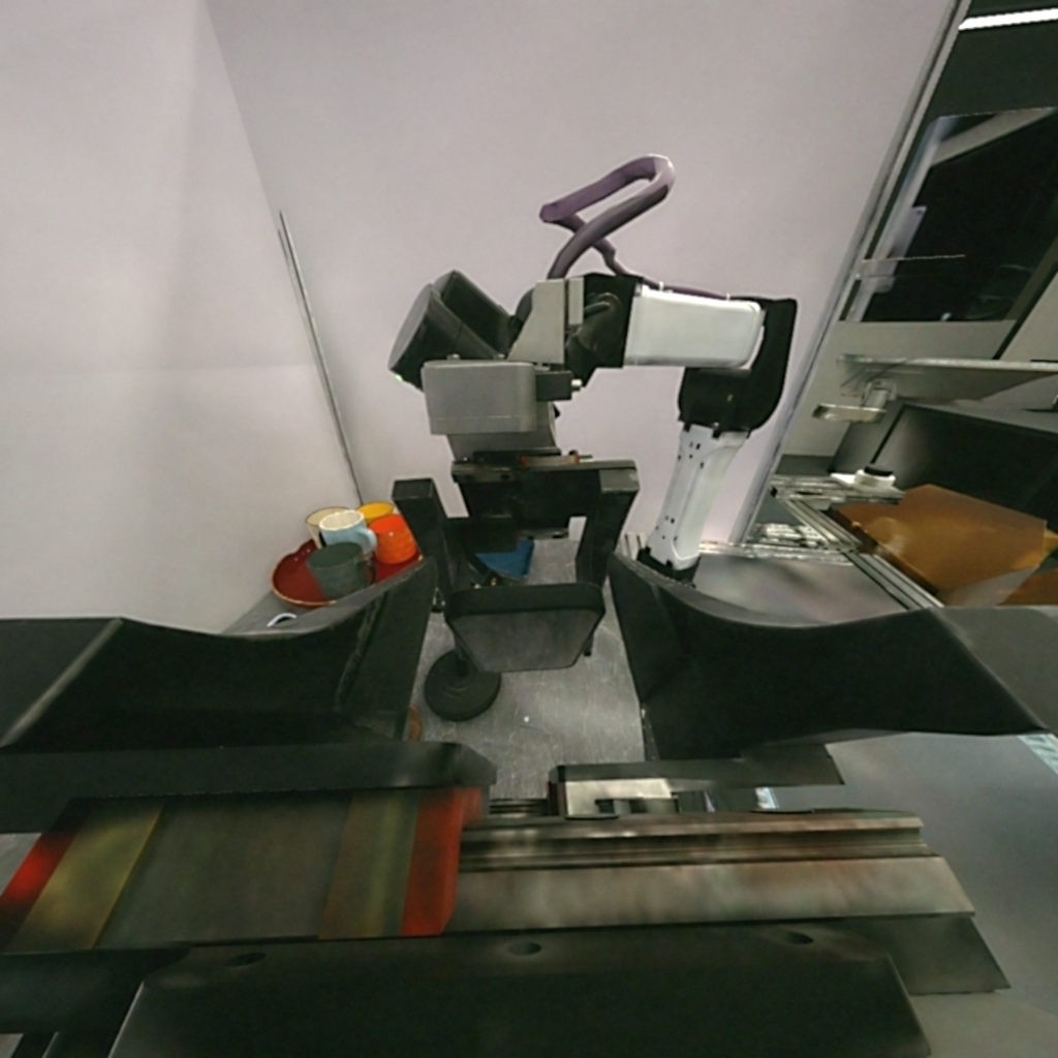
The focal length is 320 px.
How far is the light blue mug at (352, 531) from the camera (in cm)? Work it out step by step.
Physical span ≈ 12.5 cm
Endpoints: (322, 519), (375, 541)
Span in the image = sqrt((375 - 322)^2 + (541 - 519)^2) = 57 px
Depth = focal length * physical span / span in the image = 320 * 12.5 / 57 = 70.2 cm
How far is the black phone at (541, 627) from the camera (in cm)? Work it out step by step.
Physical span ≈ 7.4 cm
Endpoints: (451, 632), (599, 624)
Span in the image = sqrt((599 - 451)^2 + (632 - 624)^2) = 148 px
Depth = focal length * physical span / span in the image = 320 * 7.4 / 148 = 16.0 cm
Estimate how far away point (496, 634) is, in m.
0.167
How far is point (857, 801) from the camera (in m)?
0.347
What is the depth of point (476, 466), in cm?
17.5
